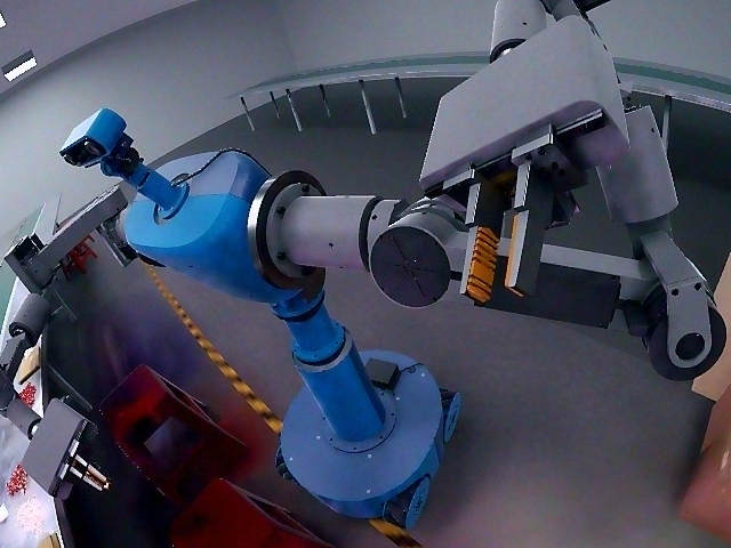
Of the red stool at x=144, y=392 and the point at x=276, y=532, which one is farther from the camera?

red stool at x=144, y=392

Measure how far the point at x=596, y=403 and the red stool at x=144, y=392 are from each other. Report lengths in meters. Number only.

1.714

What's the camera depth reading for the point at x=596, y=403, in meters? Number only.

1.189

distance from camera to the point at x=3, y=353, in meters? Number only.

0.452

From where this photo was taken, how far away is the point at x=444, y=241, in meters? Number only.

0.318

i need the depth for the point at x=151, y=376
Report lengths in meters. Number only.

1.234

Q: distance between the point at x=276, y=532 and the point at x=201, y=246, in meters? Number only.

0.722

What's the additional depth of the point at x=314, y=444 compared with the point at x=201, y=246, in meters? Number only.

0.656

